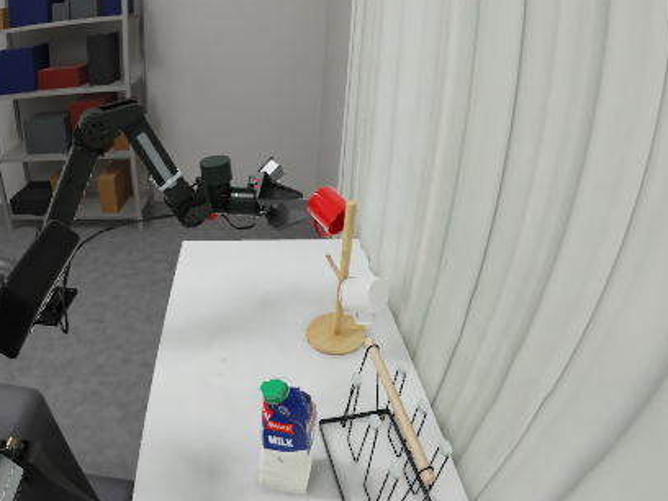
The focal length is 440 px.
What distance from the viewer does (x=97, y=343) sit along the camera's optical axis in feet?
5.887

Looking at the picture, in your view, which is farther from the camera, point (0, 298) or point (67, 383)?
point (67, 383)

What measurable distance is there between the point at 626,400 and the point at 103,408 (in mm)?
1707

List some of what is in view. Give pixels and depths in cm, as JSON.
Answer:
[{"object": "red mug", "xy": [321, 207], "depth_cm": 81.0}, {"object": "black wire cup rack", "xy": [424, 408], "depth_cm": 58.1}, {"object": "wooden mug tree", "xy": [336, 339], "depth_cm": 92.1}, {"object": "white mug", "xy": [374, 292], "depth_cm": 81.3}]

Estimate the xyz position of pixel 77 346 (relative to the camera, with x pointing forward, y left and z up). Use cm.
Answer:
(175.2, 115.1, -45.8)

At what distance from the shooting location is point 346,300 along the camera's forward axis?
0.834 metres

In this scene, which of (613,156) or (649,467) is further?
(613,156)

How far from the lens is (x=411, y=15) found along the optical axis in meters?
0.817

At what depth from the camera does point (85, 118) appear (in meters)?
0.630

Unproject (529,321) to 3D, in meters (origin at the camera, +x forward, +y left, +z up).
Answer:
(0.509, -0.242, -0.090)

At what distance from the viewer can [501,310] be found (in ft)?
1.890

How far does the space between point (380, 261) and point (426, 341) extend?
1.101ft

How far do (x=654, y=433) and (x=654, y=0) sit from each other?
36.9 centimetres

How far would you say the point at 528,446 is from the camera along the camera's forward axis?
1.594 feet

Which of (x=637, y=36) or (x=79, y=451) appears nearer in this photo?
(x=637, y=36)

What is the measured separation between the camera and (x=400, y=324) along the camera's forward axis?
983mm

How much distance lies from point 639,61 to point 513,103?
216mm

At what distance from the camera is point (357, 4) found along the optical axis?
1216 mm
